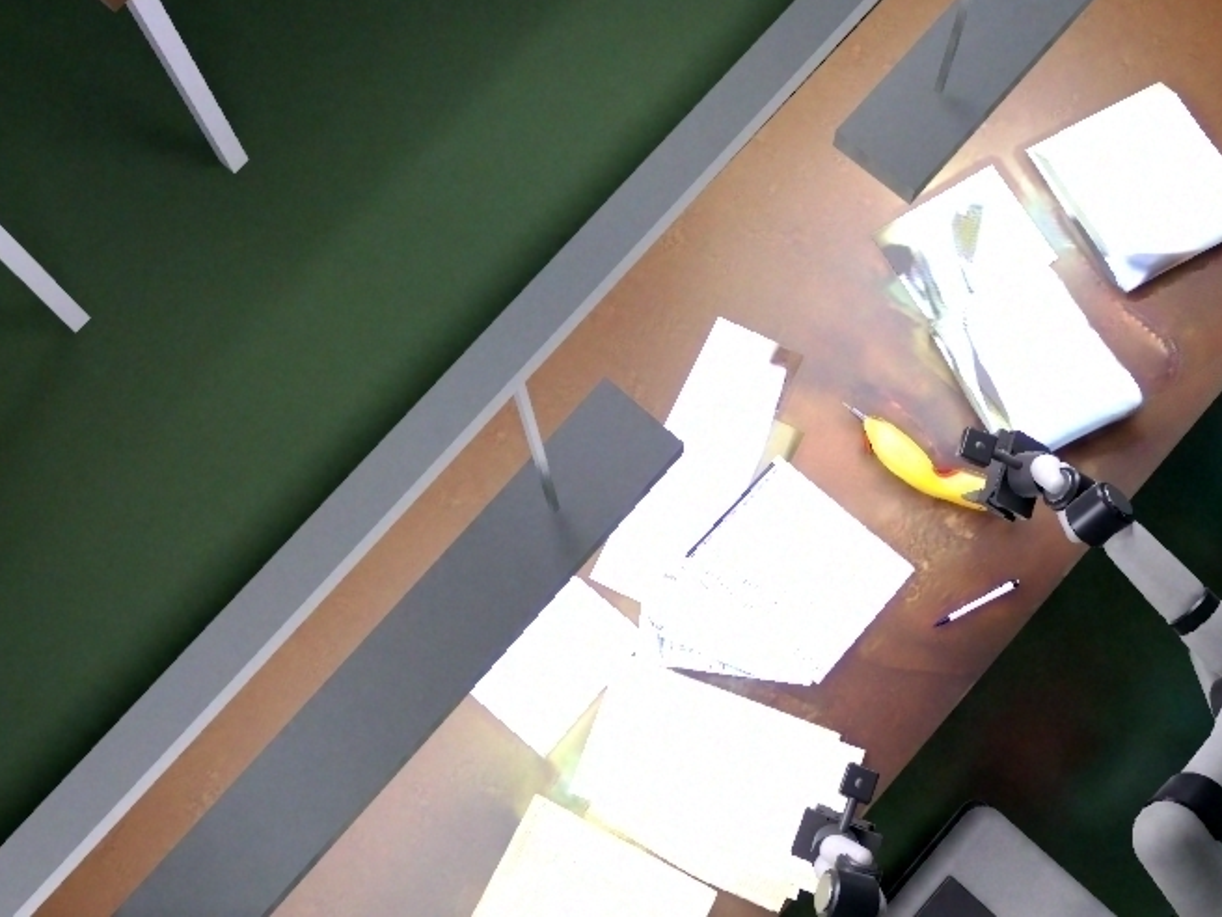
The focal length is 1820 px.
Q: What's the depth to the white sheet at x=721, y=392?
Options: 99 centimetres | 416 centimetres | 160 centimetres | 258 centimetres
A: 258 centimetres
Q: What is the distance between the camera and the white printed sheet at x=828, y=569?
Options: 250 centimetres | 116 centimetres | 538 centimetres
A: 250 centimetres
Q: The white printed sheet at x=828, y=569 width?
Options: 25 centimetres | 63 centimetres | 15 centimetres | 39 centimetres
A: 25 centimetres
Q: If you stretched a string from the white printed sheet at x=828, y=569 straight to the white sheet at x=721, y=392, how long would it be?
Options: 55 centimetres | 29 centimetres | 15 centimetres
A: 29 centimetres
